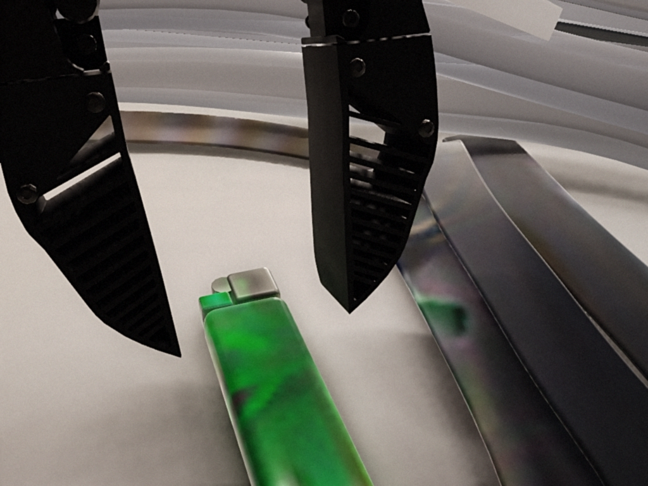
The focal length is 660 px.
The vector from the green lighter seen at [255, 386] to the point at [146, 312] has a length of 3.1 cm.
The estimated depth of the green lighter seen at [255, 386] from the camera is 15.0 cm.
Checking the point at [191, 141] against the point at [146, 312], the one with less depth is the point at [146, 312].
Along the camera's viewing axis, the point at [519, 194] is 22.1 cm out.
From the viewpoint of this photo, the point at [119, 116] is 12.6 cm away.
